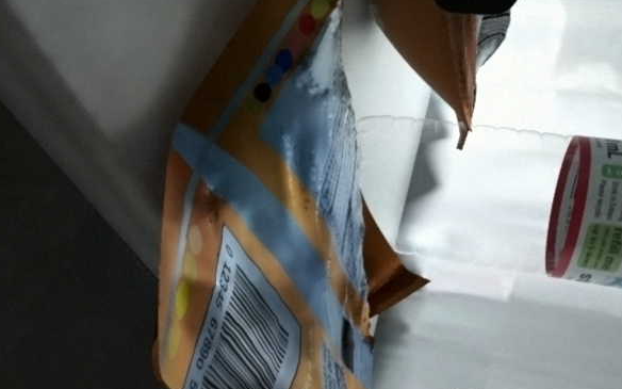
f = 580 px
* **depth at the snack bag @ (260, 154):** 11.9 cm
* **depth at the clear water bottle @ (510, 188):** 23.0 cm
* **depth at the spot at (15, 87):** 9.1 cm
* **depth at the spot at (140, 74):** 10.5 cm
* **depth at the spot at (353, 116):** 17.0 cm
